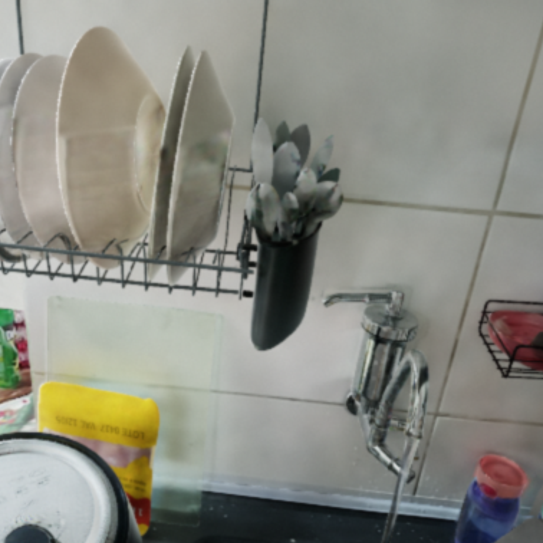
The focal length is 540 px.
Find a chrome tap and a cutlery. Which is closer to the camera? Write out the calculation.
Chrome tap: pixel (372, 382), depth ≈ 74.9 cm
Cutlery: pixel (263, 221), depth ≈ 47.8 cm
Compare the depths: 47.8 < 74.9
Closer to the camera: cutlery
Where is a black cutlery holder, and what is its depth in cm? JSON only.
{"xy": [289, 282], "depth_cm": 51.4}
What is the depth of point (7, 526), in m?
0.497
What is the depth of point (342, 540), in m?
0.879
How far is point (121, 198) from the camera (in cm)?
49.2
